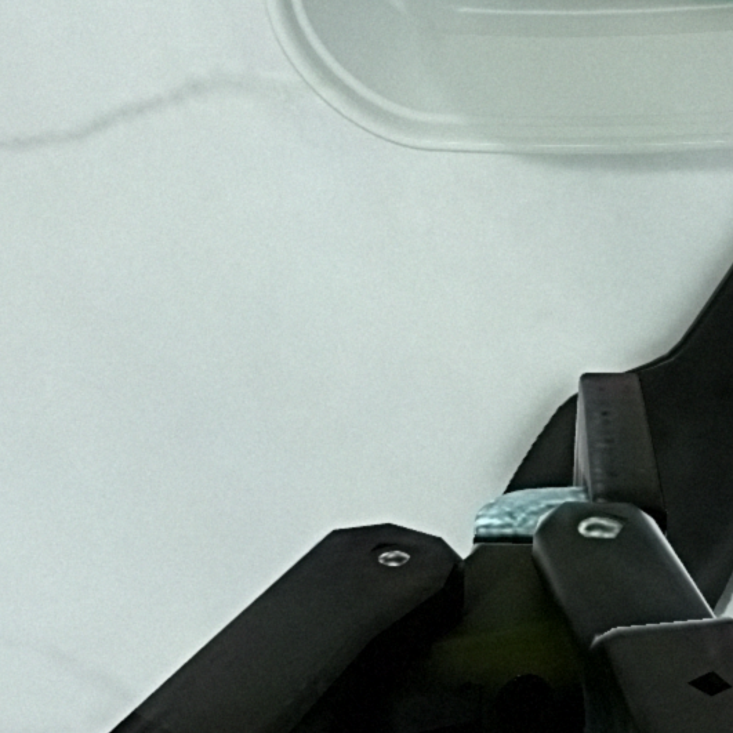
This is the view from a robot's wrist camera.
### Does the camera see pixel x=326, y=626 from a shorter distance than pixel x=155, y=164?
yes

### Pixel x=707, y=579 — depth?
about 14.8 inches

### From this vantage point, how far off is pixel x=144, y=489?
about 15.7 inches

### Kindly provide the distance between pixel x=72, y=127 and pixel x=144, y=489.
about 4.1 inches

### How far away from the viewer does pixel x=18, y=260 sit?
about 14.8 inches

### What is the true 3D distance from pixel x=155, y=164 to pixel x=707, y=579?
about 7.4 inches

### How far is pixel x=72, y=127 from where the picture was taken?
about 14.1 inches

